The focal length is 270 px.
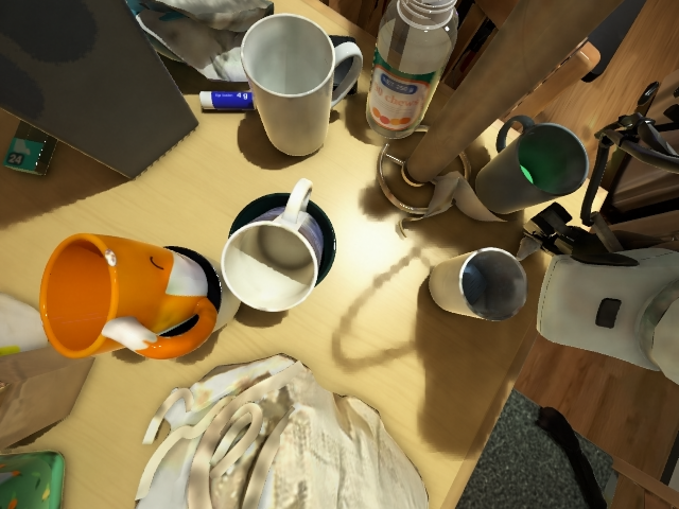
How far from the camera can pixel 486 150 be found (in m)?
0.40

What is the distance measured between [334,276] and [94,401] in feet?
1.02

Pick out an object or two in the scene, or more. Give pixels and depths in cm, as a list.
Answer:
- orange mug [111,273]: 17.2 cm
- brown cardboard tube [515,62]: 17.8 cm
- blue lip balm [219,100]: 35.2 cm
- large light grey mug [289,55]: 30.2 cm
- clear jar [412,74]: 27.5 cm
- white mug [292,239]: 29.5 cm

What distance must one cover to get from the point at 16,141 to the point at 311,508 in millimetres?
510

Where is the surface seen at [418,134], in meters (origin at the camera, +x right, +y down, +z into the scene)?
(0.115, -0.175, 0.392)

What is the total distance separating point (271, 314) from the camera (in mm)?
340

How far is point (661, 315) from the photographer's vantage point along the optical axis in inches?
6.29

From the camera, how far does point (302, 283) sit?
0.831ft

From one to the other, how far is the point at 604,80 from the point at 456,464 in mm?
1981

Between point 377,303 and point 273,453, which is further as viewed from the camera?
point 377,303

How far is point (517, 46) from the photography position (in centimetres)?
17.0

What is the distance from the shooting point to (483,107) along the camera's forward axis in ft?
0.72

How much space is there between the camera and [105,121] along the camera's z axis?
0.27 m

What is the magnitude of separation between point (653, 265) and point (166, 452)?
1.411 ft

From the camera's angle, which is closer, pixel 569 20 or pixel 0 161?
pixel 569 20

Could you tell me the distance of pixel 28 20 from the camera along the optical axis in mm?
179

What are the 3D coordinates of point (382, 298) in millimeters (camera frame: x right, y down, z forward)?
(56, 58, 355)

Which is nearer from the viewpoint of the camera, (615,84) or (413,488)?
(413,488)
